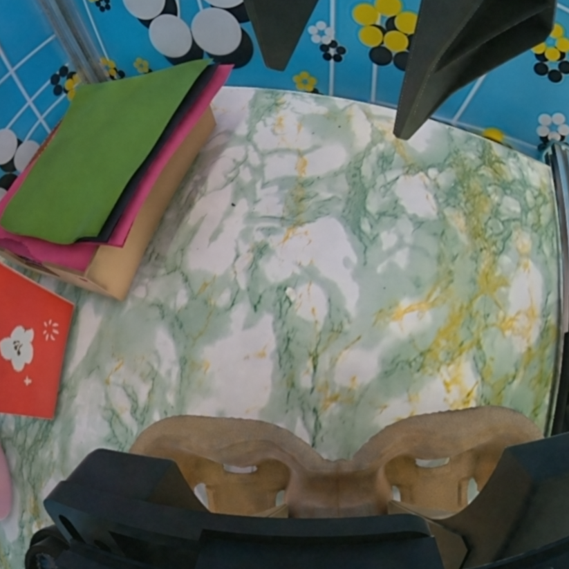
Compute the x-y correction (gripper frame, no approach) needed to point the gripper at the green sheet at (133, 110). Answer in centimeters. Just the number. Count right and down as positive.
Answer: (-18.5, -25.3)
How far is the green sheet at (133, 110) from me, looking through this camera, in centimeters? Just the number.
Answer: 21.3
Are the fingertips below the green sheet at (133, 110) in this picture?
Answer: yes
